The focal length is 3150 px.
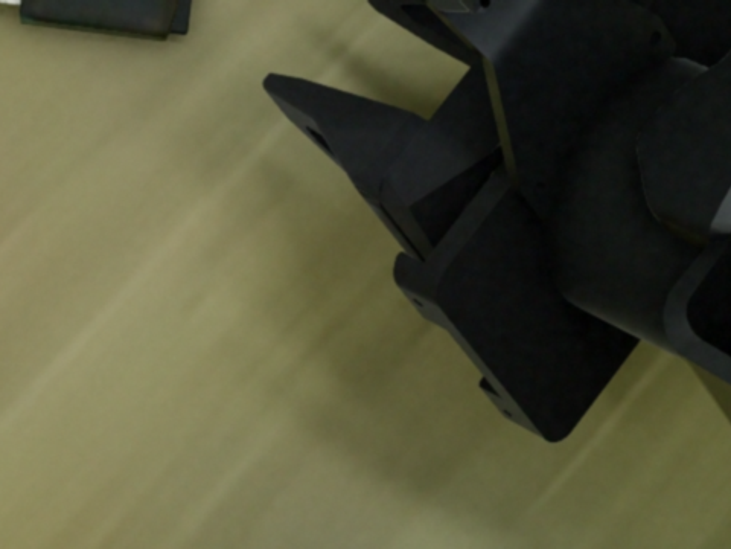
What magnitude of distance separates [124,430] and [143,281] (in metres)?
0.036

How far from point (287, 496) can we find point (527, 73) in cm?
16.9

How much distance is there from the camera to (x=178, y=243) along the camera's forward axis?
2.494ft

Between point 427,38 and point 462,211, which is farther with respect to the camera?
point 427,38

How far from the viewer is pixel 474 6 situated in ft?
1.932

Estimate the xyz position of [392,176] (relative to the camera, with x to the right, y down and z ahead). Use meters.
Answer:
(0.005, -0.020, 0.647)

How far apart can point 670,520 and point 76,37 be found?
18.6 cm

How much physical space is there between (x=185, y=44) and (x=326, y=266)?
2.54 inches

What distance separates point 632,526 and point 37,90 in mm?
178

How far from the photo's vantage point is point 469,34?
609 millimetres

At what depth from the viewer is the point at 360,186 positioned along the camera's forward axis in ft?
2.141

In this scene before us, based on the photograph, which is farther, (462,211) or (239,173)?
(239,173)

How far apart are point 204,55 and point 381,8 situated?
0.058 meters

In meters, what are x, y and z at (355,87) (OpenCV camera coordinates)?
(-0.002, -0.046, 0.771)

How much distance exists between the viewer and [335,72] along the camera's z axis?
0.771 metres

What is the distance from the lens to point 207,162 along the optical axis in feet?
2.507

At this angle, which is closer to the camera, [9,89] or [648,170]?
[648,170]

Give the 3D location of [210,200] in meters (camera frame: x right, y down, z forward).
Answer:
(-0.037, -0.018, 0.763)

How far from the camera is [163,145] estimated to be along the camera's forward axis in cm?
76.4

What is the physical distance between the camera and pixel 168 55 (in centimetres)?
76.8

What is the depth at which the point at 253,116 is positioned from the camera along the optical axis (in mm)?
767
